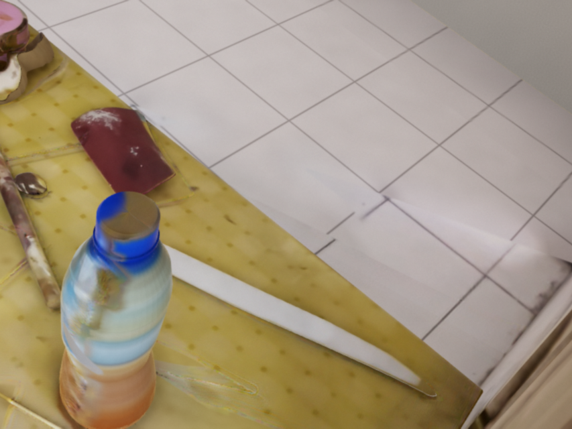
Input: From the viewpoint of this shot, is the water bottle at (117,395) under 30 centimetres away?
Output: no
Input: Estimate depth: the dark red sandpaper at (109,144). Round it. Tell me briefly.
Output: About 67 centimetres from the camera.
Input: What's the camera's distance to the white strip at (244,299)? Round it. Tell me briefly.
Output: 59 centimetres.
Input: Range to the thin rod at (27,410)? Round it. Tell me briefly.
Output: Around 50 centimetres.
